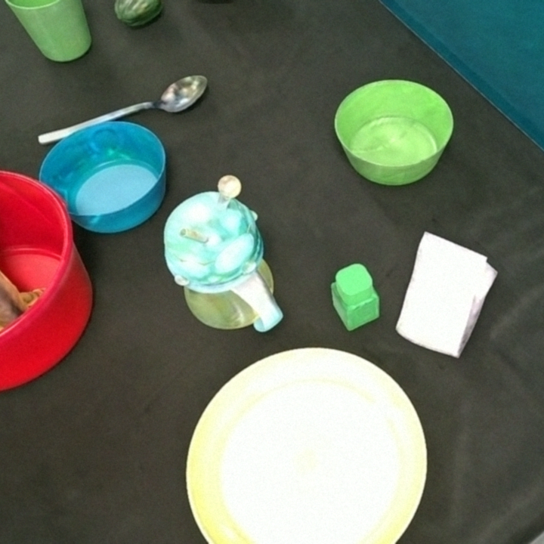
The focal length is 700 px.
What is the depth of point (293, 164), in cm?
72.0
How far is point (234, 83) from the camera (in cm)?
78.4
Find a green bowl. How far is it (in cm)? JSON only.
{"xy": [407, 124], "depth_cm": 74.4}
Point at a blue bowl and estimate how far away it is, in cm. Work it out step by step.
Location: (115, 173)
Edge pixels: (75, 131), (147, 219)
Size in the image = sqrt((147 - 75)**2 + (219 - 131)**2) = 114 px
Actual size ~ 11.6 cm
Depth = focal length * actual size / size in the image = 700 * 11.6 / 114 = 71.2 cm
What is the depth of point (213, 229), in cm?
52.6
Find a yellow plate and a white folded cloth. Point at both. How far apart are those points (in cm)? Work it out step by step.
Yellow plate: pixel (274, 475), depth ~ 54.6 cm
White folded cloth: pixel (461, 288), depth ~ 62.7 cm
Difference across the image ~ 21.1 cm
Depth difference = 62.7 - 54.6 = 8.1 cm
Total distance = sqrt(difference across the image**2 + depth difference**2) = sqrt(21.1**2 + 8.1**2) = 22.6 cm
